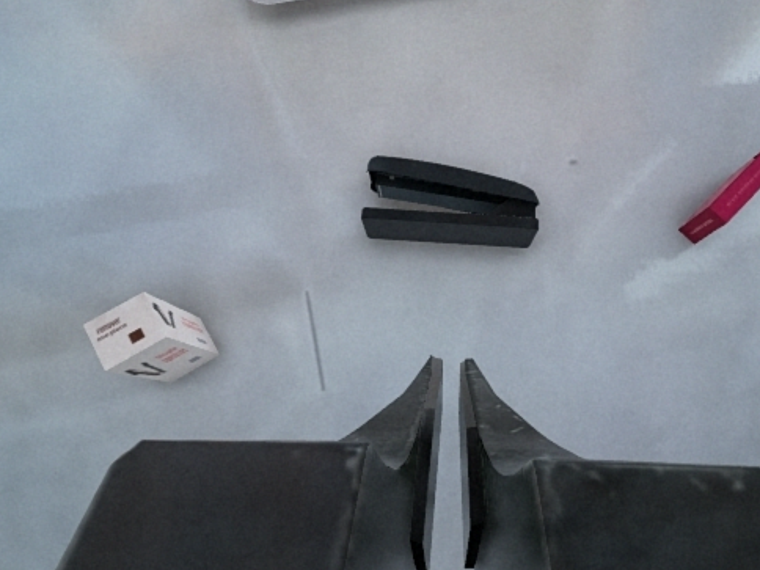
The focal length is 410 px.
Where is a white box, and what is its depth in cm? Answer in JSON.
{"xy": [140, 338], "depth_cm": 23.0}
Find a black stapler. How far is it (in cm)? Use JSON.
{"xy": [490, 219], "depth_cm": 27.7}
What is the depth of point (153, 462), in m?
0.033
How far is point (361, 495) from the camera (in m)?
0.033
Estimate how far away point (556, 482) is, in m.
0.032
